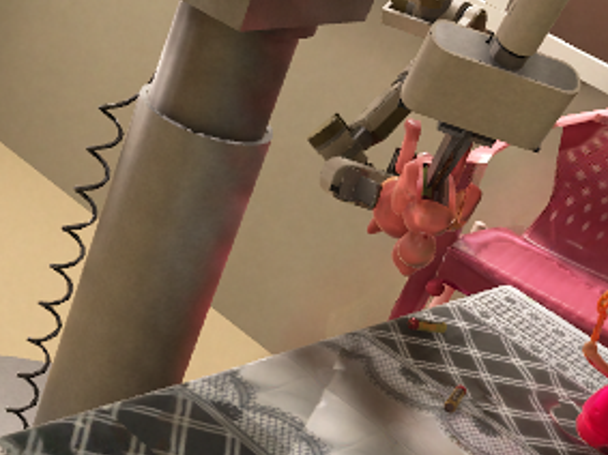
How far off is pixel <523, 189> from the pink animal toy at pixel <428, 217>? 122 centimeters
ok so pixel <523, 189> and pixel <355, 7>, which one is further away from the camera in this shot pixel <523, 189>
From the camera, how far is the pink animal toy at pixel <428, 217>? 125 centimeters
Which sits in front relative to the camera, pixel <54, 372> or pixel <471, 74>? pixel <471, 74>
Compute the depth of pixel <48, 432> in camera coordinates. 106 centimeters
Depth estimate for pixel <591, 86>, please. 231 centimeters
camera to pixel <278, 170> distance pls 281 centimeters
